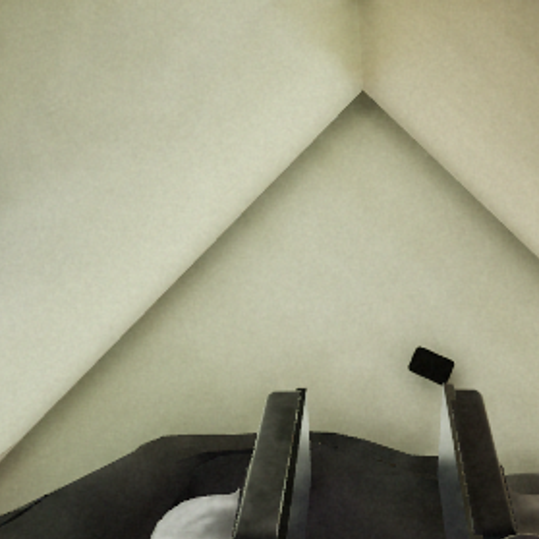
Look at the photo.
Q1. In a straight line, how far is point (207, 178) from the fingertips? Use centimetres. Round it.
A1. 7 cm

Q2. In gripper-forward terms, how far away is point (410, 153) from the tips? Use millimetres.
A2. 91 mm

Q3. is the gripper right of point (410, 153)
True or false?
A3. false

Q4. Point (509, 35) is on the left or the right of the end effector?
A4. right

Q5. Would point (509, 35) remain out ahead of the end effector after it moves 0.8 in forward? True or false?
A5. false

